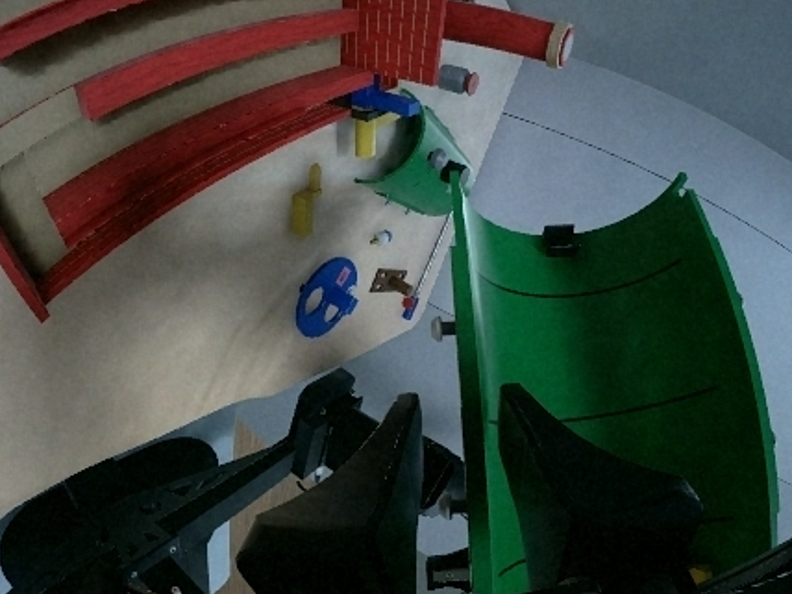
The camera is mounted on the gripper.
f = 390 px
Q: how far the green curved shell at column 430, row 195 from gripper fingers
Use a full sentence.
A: The distance from the fingertips to the green curved shell at column 430, row 195 is 37.5 cm.
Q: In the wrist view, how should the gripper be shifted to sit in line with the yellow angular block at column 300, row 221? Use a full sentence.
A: Depth aside, aligning with the yellow angular block at column 300, row 221 needs a move of 12.6 cm left and 3.3 cm up.
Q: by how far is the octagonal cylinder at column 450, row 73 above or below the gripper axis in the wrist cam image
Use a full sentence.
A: Looking through the wrist camera, the vertical separation between the gripper's forward line and the octagonal cylinder at column 450, row 73 is 19.4 cm up.
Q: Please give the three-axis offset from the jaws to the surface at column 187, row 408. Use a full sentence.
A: To bring the fingertips to the surface at column 187, row 408, the gripper must move 23.6 cm left, 11.9 cm down and 14.9 cm forward.
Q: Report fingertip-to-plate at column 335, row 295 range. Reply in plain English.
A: Distance from the fingertips to the plate at column 335, row 295: 33.8 cm.
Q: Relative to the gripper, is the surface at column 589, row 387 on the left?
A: no
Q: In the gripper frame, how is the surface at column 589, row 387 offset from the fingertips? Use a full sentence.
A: The hand-frame displacement from the fingertips to the surface at column 589, row 387 is 6.2 cm right, 2.0 cm down and 4.2 cm forward.
